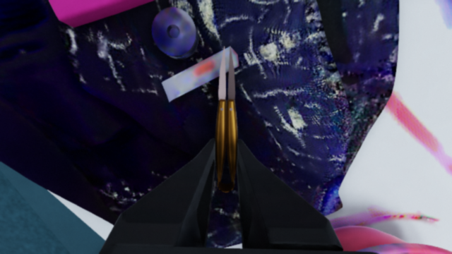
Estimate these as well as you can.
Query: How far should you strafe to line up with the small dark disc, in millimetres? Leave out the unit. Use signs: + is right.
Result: -32
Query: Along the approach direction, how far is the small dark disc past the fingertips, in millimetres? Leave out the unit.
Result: 21
